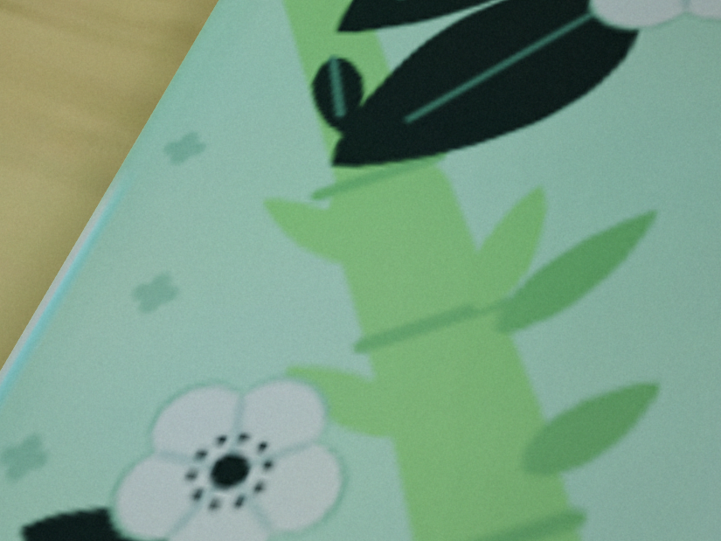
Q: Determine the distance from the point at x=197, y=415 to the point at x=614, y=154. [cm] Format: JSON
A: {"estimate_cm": 4.2}
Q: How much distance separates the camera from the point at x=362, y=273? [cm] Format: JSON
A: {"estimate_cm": 10.1}
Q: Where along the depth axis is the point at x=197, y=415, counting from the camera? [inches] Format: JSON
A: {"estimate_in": 3.7}
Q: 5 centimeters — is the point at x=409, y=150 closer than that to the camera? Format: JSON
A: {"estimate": false}
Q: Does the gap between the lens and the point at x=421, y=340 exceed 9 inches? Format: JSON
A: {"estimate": false}
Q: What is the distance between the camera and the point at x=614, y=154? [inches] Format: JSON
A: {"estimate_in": 4.1}
